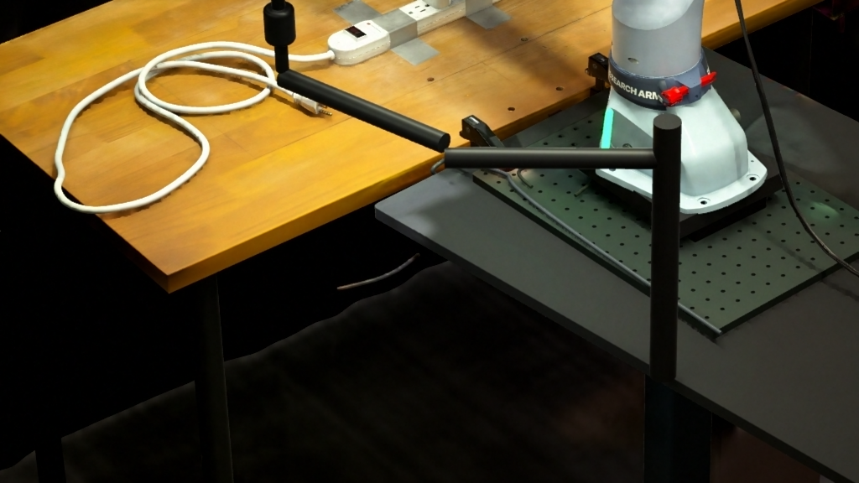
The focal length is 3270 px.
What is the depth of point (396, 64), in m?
4.43
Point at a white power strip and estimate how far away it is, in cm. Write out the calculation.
Pixel: (374, 38)
Opposite edges: (331, 54), (386, 31)
Apparent size = sqrt((386 - 331)^2 + (54 - 31)^2) = 60 px
Physical size ≈ 8.5 cm
Distance = focal length * physical size / apparent size = 3270 * 8.5 / 60 = 463.2 cm
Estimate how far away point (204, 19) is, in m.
4.53
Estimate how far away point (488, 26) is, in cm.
449.8
